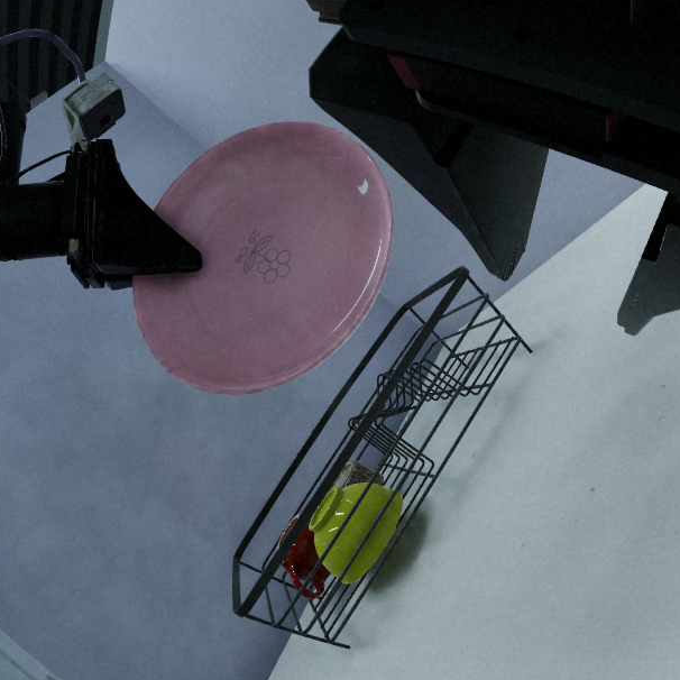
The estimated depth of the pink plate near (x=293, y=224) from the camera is 15.9 inches.
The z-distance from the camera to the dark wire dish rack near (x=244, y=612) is 18.5 inches.
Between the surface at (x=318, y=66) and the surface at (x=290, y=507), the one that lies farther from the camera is the surface at (x=290, y=507).
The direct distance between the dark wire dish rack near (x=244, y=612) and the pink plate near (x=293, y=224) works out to 13.0 inches.
